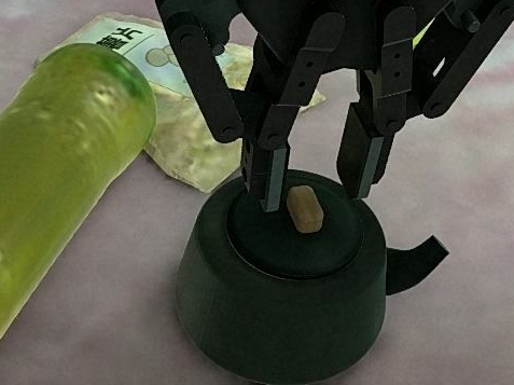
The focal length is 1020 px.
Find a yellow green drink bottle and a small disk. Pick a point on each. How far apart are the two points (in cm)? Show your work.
Yellow green drink bottle: at (72, 153), depth: about 45.7 cm
Small disk: at (303, 248), depth: about 42.7 cm
Gap in the image plane: about 11.1 cm
Depth gap = 45.7 - 42.7 = 3.0 cm
Distance = sqrt(gap in the image plane^2 + depth gap^2) = sqrt(11.1^2 + 3.0^2) = 11.5 cm
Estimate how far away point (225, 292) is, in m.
0.419
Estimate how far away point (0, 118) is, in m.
0.466
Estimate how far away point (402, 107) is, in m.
0.393
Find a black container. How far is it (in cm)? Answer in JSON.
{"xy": [281, 317], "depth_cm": 41.5}
